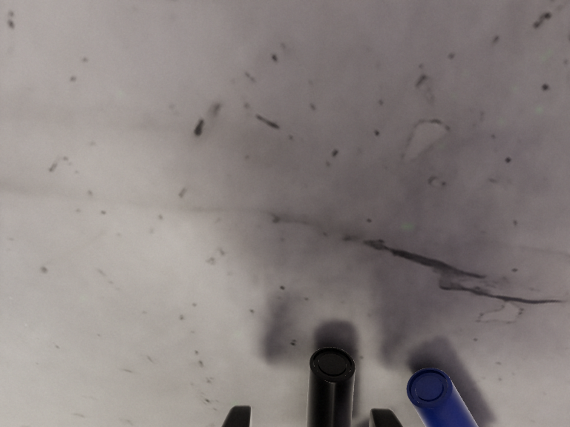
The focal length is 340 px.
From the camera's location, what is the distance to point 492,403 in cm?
10.8

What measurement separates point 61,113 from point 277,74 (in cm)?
5.4

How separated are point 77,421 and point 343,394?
0.099 m

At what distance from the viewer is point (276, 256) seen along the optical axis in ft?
0.309

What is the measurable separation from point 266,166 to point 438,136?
0.041m

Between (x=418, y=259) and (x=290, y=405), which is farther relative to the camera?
(x=290, y=405)

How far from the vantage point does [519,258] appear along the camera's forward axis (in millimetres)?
89

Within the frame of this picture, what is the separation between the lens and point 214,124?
82 millimetres

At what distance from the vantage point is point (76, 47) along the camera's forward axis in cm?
7.8

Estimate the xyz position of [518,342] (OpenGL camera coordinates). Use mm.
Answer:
(67, -37, -99)

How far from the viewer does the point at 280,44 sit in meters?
0.075

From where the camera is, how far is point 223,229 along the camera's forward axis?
0.092 meters

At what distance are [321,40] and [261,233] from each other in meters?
0.048

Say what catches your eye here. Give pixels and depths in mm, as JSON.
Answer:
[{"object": "black pen cap", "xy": [338, 388], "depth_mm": 92}]

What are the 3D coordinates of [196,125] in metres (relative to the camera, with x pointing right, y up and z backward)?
(-0.021, 0.021, -0.083)

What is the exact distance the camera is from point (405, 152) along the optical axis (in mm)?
82

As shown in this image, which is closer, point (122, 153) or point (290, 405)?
point (122, 153)
